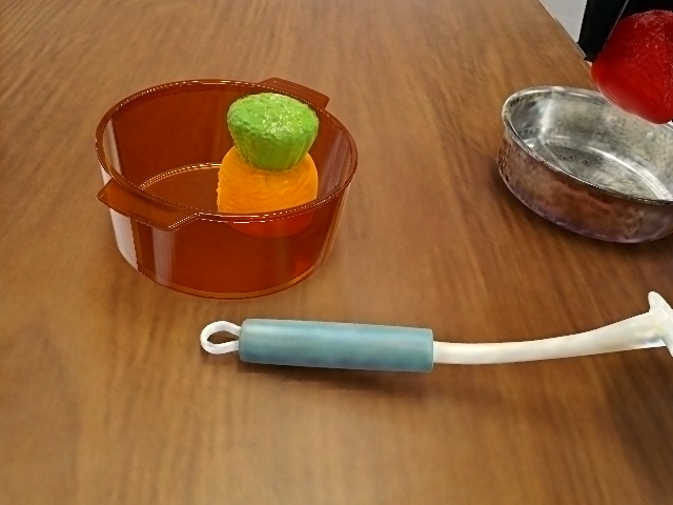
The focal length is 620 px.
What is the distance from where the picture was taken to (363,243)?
0.237 metres

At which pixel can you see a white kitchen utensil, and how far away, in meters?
(259, 335), 0.179 meters

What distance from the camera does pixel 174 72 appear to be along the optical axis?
31.9 cm

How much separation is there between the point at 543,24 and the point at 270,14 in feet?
0.691

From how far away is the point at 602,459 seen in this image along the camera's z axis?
0.179m

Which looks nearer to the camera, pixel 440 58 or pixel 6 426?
pixel 6 426

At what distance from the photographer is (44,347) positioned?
179 mm

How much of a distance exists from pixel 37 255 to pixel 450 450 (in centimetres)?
14.6

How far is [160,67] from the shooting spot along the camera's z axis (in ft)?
1.050

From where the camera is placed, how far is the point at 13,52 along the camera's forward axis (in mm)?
308

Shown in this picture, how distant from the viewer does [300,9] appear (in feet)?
1.354

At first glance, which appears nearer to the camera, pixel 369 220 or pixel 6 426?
pixel 6 426

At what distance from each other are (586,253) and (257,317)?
0.141m

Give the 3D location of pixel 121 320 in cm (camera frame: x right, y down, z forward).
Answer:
(-6.6, 2.1, 19.1)

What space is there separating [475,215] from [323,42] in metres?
0.173

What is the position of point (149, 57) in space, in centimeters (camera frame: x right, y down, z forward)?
(-9.9, -10.3, 32.7)

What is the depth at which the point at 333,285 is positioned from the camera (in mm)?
217

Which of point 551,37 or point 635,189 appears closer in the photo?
point 635,189
